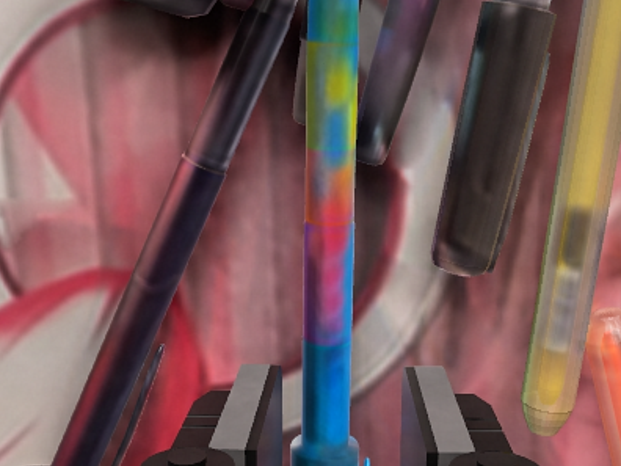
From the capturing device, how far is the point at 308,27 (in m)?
0.148

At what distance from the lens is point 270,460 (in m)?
0.137

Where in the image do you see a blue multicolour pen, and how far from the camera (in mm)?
[333,446], 165 mm

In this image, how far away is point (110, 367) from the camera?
168 millimetres

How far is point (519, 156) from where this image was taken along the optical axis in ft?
0.516

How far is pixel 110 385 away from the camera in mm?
169

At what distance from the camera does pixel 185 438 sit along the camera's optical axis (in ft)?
0.430

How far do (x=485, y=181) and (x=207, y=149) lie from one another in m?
0.049

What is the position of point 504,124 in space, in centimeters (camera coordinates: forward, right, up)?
(15.1, 3.3, 1.8)

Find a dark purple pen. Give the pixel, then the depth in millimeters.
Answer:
[228,121], 158 millimeters

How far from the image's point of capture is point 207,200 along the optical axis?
0.162 meters

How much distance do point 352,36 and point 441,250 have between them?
4.1cm

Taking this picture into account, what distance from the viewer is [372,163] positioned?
0.525ft

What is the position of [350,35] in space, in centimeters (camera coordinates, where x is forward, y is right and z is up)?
(14.6, 0.7, 3.2)

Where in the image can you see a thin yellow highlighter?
(560, 280)

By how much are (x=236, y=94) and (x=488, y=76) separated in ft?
0.143
